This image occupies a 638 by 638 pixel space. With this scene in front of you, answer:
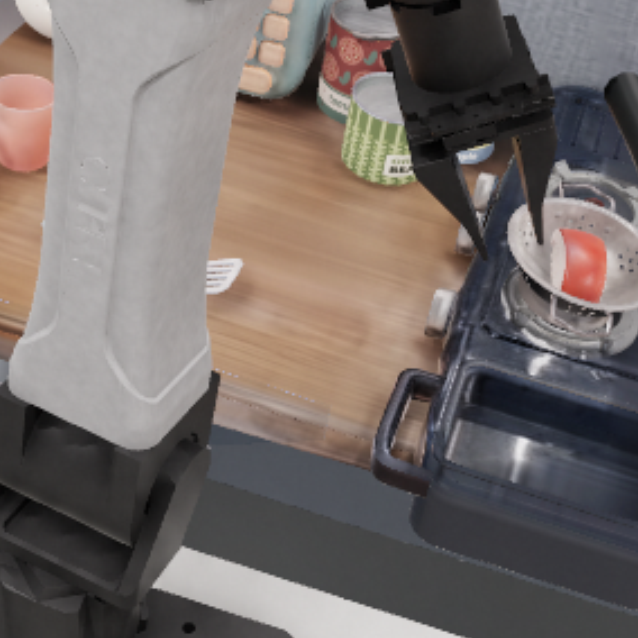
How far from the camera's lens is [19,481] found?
0.564 metres

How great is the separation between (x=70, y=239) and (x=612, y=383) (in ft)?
1.274

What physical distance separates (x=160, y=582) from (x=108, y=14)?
34.0 cm

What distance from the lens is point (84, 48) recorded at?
1.448 ft

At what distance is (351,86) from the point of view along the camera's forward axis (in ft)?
3.218

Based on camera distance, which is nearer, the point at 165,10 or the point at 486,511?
the point at 165,10

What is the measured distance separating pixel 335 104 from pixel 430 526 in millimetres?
389

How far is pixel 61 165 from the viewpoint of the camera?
47.4cm

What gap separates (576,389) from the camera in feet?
2.499

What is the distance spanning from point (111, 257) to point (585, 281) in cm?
37.1

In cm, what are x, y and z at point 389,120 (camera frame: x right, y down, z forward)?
(4.8, -13.5, 92.1)

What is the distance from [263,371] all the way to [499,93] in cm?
21.9

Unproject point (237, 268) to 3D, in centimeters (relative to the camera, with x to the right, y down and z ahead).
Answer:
(-5.0, -3.1, 84.0)

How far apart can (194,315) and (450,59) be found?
0.816ft

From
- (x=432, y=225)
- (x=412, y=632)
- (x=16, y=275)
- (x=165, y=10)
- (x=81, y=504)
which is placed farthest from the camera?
(x=432, y=225)

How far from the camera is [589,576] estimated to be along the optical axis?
70.4cm

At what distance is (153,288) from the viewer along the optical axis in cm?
49.2

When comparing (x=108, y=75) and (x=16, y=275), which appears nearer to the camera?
(x=108, y=75)

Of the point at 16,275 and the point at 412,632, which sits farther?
the point at 16,275

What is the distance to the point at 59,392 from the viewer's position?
53.0cm

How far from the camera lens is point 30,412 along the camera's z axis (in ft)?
1.785

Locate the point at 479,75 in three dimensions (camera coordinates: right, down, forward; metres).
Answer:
(0.085, -0.130, 0.716)

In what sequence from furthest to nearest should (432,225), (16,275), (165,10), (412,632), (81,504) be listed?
(432,225), (16,275), (412,632), (81,504), (165,10)
